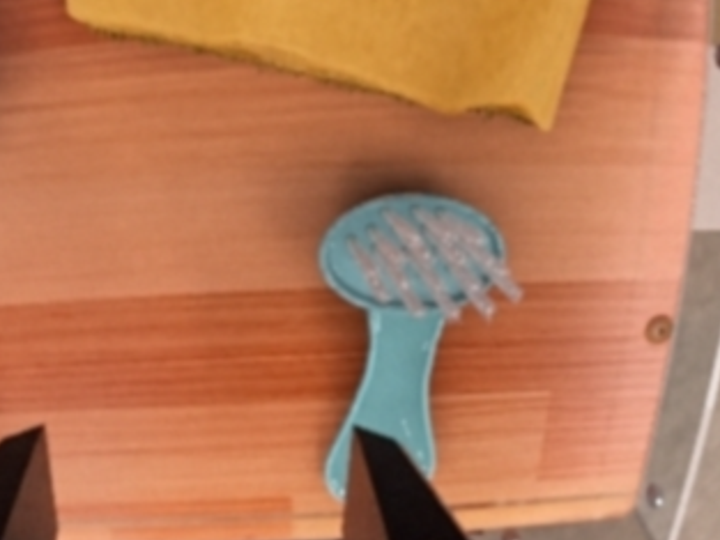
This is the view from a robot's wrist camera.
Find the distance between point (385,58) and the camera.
~17.9 centimeters
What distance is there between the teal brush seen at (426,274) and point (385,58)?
~4.8 centimeters
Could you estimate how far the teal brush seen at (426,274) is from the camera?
~17.5 centimeters
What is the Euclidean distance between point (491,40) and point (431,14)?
~1.4 centimeters
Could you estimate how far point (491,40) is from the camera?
~17.6 centimeters
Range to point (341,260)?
~18.8 centimeters
